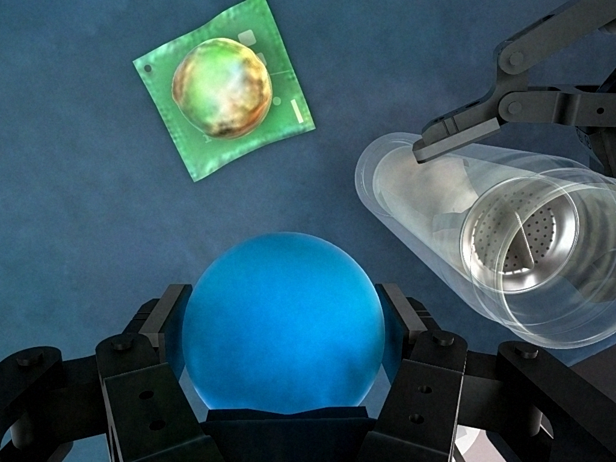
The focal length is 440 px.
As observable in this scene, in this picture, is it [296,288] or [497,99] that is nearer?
[296,288]

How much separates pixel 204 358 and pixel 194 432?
1.86 inches

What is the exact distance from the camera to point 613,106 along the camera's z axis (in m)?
0.167

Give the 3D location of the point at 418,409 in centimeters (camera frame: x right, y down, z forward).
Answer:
(1.9, 3.1, 7.6)

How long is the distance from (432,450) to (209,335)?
2.65 inches

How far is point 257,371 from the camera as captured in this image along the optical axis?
0.359 feet

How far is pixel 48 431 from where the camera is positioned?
9.7cm

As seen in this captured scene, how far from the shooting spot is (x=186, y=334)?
124 mm

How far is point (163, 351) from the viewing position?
0.114 metres

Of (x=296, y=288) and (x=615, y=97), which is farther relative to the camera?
(x=615, y=97)

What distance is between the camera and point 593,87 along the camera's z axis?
7.52 inches

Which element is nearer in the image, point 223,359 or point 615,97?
point 223,359

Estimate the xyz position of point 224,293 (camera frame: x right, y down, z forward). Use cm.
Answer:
(-2.2, 1.7, 11.7)

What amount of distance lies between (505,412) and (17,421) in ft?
0.361

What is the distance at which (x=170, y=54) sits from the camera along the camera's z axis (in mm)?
288

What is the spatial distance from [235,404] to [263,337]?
0.021 m

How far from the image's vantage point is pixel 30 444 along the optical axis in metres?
0.097
